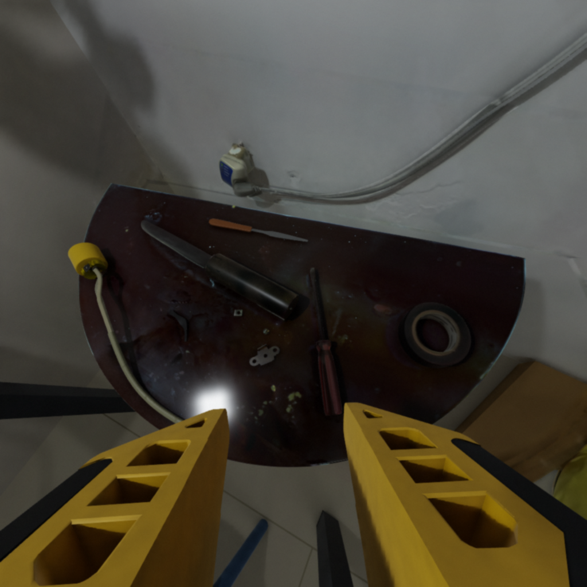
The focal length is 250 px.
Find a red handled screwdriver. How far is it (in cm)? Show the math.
Location: (324, 350)
Edges: (311, 268), (333, 414)
Size in pixels = sqrt((333 - 311)^2 + (414 - 268)^2) = 148 px
True size: about 15.3 cm
Distance = focal length * true size / size in pixels = 250 * 15.3 / 148 = 25.8 cm
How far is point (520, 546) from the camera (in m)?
0.034
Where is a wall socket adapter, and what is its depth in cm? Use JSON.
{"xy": [231, 167], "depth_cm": 48.7}
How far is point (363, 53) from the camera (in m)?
0.307
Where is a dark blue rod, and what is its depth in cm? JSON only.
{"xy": [254, 539], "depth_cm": 58.7}
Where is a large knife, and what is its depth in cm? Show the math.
Location: (213, 268)
Edges: (210, 277), (223, 255)
Size in pixels = sqrt((223 - 210)^2 + (277 - 255)^2) = 26 px
True size: about 3.0 cm
Distance = focal length * true size / size in pixels = 250 * 3.0 / 26 = 28.8 cm
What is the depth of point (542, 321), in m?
0.583
